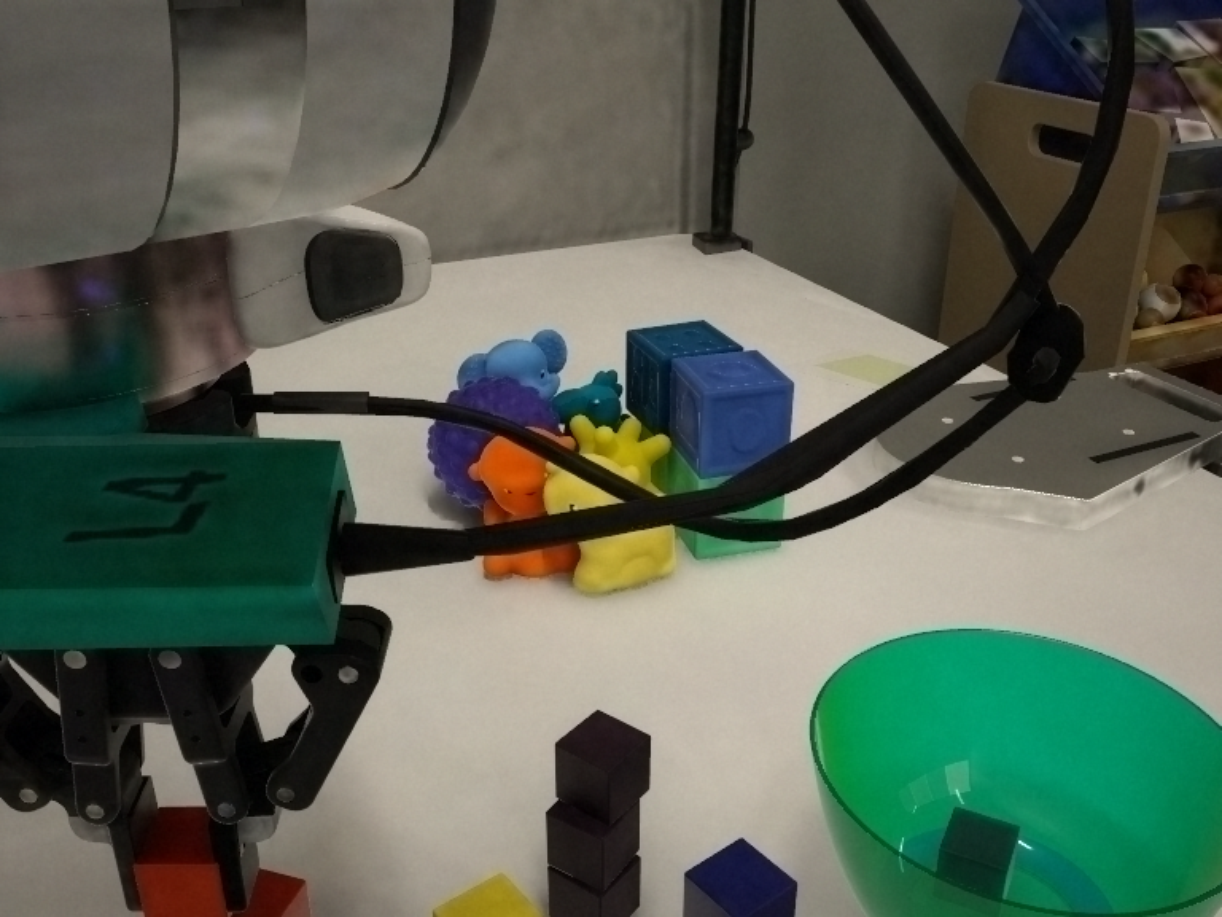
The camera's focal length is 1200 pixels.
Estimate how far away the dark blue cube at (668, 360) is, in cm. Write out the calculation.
True size ~ 7.4 cm
Edge pixels: (627, 409), (702, 320)
Size in the image = sqrt((702 - 627)**2 + (409 - 320)**2) = 116 px
Depth = focal length * true size / size in the image = 1200 * 7.4 / 116 = 76.6 cm
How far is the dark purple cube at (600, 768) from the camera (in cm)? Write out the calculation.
True size ~ 3.5 cm
Edge pixels: (580, 809), (623, 723)
Size in the image = sqrt((623 - 580)**2 + (809 - 723)**2) = 96 px
Depth = focal length * true size / size in the image = 1200 * 3.5 / 96 = 43.8 cm
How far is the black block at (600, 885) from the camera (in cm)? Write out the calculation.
True size ~ 3.6 cm
Edge pixels: (547, 885), (641, 885)
Size in the image = 641 - 547 = 94 px
Depth = focal length * true size / size in the image = 1200 * 3.6 / 94 = 46.0 cm
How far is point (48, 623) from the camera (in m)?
0.22
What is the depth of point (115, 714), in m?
0.34
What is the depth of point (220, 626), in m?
0.22
